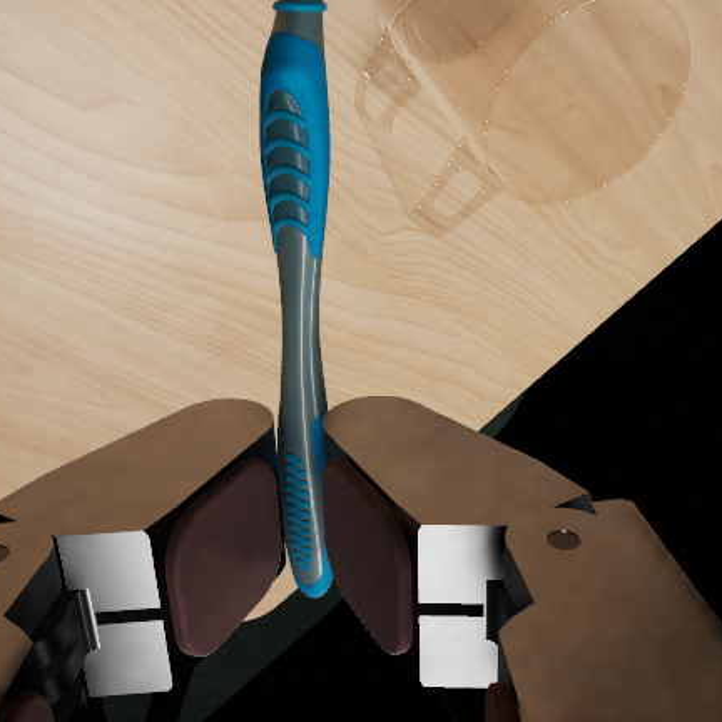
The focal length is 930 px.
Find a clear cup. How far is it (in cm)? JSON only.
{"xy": [492, 74], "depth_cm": 28.5}
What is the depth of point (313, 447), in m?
0.182
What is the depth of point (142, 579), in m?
0.150
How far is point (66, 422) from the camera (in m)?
0.449
